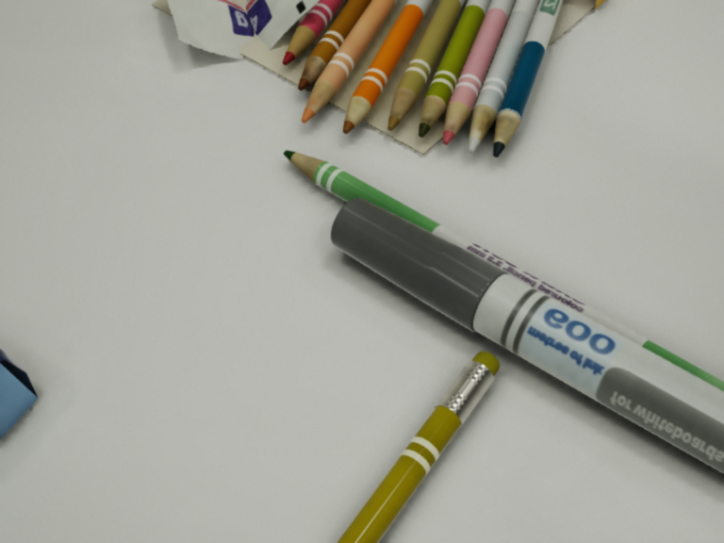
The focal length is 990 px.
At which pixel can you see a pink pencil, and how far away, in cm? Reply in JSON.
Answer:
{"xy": [479, 69], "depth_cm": 29.7}

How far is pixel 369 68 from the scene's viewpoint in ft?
0.987

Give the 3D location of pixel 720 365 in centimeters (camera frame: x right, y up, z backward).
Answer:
(8.6, -2.2, -23.6)

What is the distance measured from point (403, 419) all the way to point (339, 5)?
156 millimetres

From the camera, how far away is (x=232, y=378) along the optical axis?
24.1cm

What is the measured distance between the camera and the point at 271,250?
26.7cm

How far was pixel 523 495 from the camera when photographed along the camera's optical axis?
0.714ft

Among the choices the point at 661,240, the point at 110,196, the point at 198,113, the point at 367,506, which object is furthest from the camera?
the point at 198,113

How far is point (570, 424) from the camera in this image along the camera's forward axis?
228 mm

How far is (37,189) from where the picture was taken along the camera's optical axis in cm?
28.7

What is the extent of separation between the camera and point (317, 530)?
21.5 cm

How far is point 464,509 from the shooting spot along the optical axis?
216 millimetres

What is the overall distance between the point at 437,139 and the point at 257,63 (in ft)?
0.223

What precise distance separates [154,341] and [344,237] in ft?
0.180

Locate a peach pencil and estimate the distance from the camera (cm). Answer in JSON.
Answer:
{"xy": [342, 56], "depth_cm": 30.4}

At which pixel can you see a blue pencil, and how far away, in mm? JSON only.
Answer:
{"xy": [517, 89], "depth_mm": 290}

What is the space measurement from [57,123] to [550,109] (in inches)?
5.91

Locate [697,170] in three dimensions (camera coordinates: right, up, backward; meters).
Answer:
(0.094, 0.028, -0.277)

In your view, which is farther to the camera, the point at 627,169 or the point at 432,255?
the point at 627,169

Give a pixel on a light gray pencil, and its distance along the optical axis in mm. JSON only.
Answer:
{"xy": [508, 54], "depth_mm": 300}

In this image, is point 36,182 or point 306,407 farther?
point 36,182
